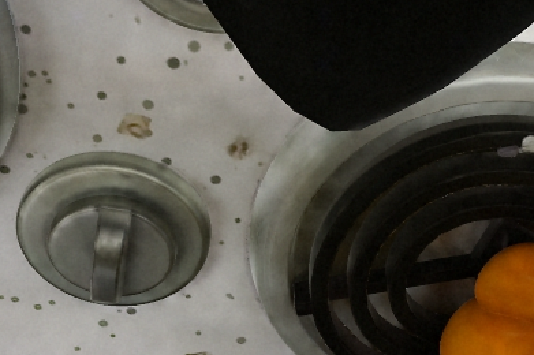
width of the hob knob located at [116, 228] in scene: 1.4 inches
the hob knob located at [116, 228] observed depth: 8.3 inches
